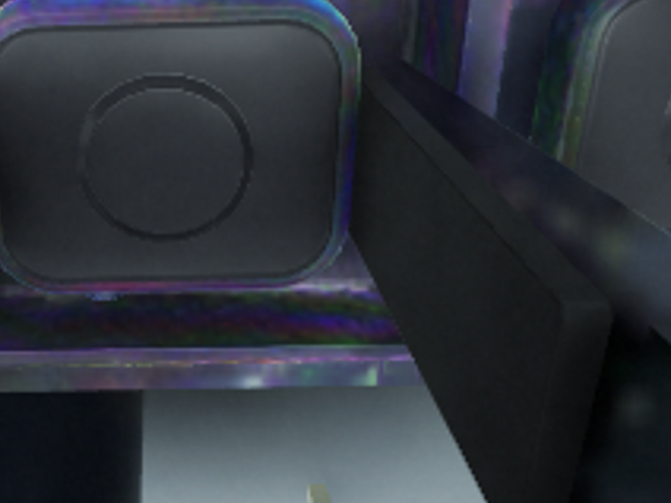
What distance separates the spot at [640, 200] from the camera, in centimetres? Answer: I'd say 12.4 cm.
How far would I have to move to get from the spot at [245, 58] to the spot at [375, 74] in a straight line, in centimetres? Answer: Estimated: 1.8 cm.
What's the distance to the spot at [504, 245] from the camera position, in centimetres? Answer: 6.2 cm.
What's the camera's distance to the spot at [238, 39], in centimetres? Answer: Estimated at 9.4 cm.
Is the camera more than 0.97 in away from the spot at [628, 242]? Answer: Yes
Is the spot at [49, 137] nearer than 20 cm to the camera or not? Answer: Yes
